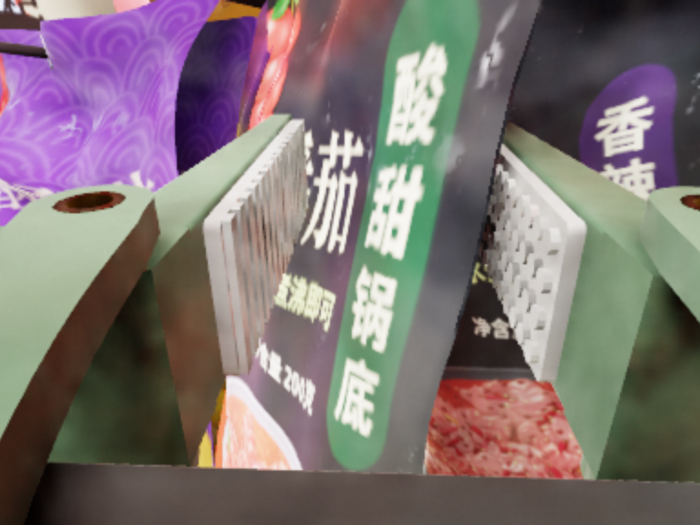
- depth reading for the spot at <374, 239>: 10 cm
- depth reading for the spot at <409, 345>: 9 cm
- depth reading for the spot at <113, 48>: 22 cm
- depth reading for the spot at <620, 92>: 14 cm
- depth reading for the spot at <423, 115>: 9 cm
